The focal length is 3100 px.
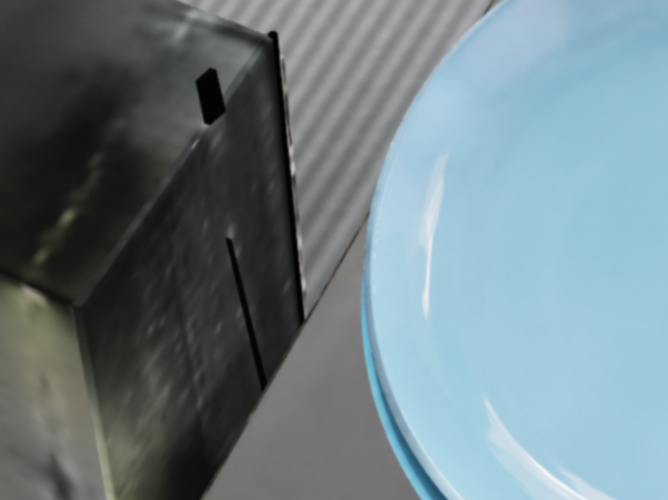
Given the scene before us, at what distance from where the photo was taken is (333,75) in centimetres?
166.1

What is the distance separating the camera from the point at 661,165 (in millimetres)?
409

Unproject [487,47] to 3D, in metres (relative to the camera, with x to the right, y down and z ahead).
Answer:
(0.020, -0.027, 0.413)

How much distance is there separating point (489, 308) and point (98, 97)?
1.674 feet

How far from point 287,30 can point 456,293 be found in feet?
4.222

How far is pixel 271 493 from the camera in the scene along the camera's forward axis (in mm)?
553

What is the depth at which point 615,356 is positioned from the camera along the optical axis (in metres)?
0.400

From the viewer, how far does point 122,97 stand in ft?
2.965

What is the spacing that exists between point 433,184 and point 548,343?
0.027m

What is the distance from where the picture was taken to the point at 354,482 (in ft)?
1.818

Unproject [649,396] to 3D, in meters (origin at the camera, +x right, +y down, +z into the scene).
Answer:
(0.040, 0.019, 0.397)

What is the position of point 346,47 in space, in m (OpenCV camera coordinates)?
(0.007, -0.110, 1.675)

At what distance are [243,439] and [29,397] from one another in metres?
0.351

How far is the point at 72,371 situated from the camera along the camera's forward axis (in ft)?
2.884

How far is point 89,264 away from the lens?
86.2 centimetres

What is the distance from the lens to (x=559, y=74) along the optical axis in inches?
16.35

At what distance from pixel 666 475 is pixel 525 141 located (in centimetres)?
5.1
